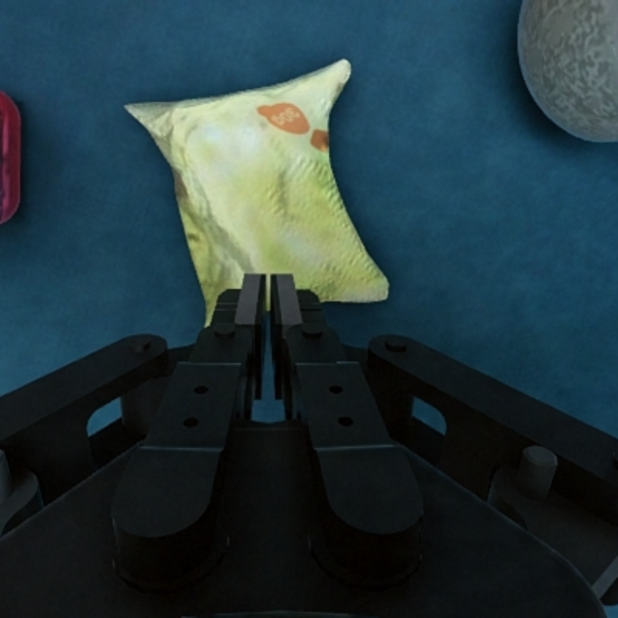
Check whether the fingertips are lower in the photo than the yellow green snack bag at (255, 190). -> Yes.
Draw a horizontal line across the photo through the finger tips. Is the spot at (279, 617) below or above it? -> The spot at (279, 617) appears below the finger tips in the photo.
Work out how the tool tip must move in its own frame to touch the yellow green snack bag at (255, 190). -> The move is 0.5 centimetres left, 2.1 centimetres up and 7.0 centimetres forward.
